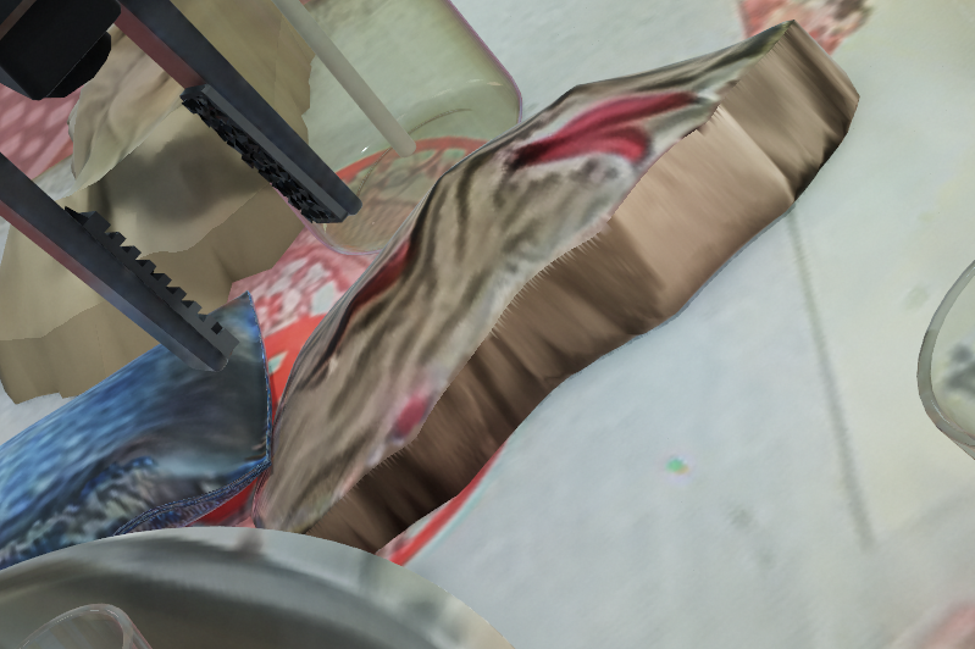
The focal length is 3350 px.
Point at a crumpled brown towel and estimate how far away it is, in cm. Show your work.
Location: (576, 239)
Opposite edges: (252, 499), (809, 35)
Span in the image = √((809 - 252)² + (499 - 35)²) = 725 px
Real span ≈ 18.8 cm
Depth = focal length × real span / span in the image = 3350 × 18.8 / 725 = 86.9 cm
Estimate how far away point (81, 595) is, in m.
0.85
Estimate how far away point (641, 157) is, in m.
0.83
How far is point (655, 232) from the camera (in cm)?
82.9
